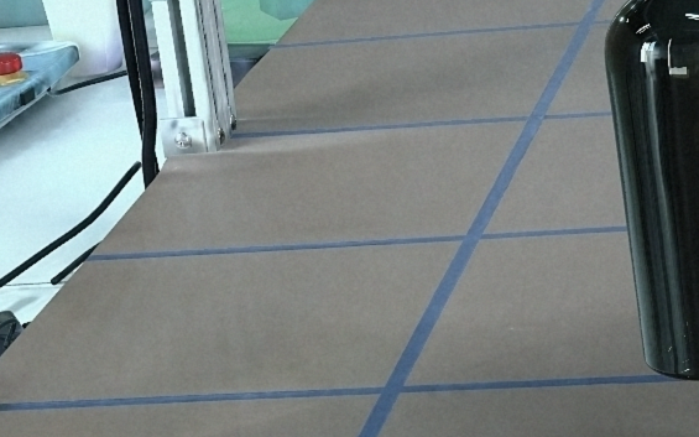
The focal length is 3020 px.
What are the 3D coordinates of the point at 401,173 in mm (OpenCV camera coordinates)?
(33, -28, 1924)

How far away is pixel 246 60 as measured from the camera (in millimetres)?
2489

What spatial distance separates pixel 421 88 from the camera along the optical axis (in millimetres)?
2117

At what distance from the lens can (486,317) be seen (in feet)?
5.395

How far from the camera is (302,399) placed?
1.562 metres

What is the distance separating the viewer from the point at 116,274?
5.913 ft

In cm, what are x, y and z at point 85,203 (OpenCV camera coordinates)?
(-19.5, -1.1, 224.3)

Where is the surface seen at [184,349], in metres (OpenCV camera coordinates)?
(-0.090, 0.072, 1.658)

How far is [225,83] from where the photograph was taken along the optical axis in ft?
6.776

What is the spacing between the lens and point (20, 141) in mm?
2434

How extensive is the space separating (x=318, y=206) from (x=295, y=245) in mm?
76

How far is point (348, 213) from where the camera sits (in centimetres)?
185.8

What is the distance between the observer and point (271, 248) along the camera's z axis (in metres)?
1.811
